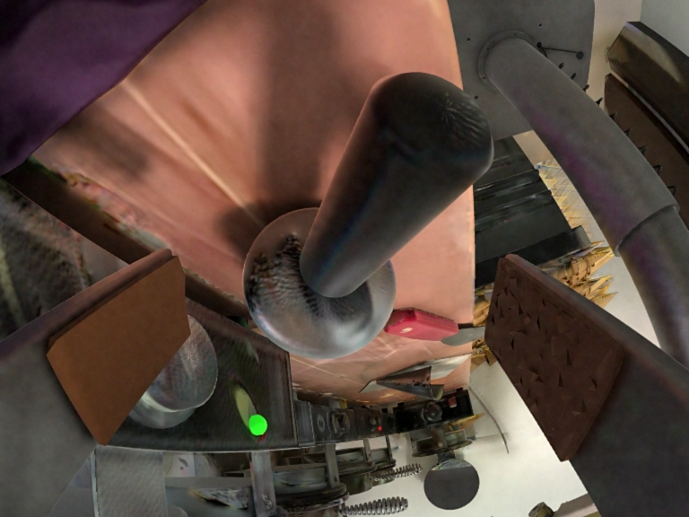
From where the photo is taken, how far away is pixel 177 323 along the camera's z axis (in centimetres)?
7.9

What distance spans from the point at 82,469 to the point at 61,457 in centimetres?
35.0

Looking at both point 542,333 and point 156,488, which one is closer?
point 542,333

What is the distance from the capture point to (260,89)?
9.4 cm

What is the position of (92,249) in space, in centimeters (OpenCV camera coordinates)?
(-10.2, -0.3, 10.5)

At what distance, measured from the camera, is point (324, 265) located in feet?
0.31

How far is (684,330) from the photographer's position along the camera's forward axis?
0.912 feet

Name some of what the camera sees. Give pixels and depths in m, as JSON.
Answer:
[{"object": "silver-grey sheet", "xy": [400, 380], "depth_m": 0.488}, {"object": "spatula", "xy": [427, 325], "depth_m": 0.280}]

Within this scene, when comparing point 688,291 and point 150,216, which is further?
point 688,291

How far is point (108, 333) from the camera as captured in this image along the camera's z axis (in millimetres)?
50

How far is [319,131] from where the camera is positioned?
113mm

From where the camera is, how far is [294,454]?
845 millimetres

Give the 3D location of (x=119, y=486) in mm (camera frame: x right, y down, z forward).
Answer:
(-92, 93, 89)

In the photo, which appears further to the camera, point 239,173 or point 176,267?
point 239,173

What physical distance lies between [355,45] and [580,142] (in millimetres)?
580

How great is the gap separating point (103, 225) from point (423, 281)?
20.6 cm

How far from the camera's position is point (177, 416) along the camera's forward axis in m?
0.11

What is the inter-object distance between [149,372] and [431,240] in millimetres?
161
